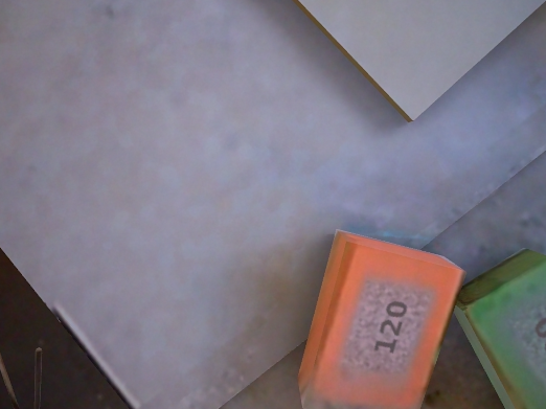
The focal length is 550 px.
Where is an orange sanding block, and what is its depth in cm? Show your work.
Location: (382, 342)
Edge pixels: (313, 316), (440, 349)
Size in the image = sqrt((440 - 313)^2 + (349 - 316)^2) = 131 px
True size ≈ 6.9 cm
Depth = focal length * true size / size in the image = 550 * 6.9 / 131 = 29.0 cm
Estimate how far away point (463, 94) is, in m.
0.323
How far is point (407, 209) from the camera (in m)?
0.325
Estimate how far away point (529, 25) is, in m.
0.320
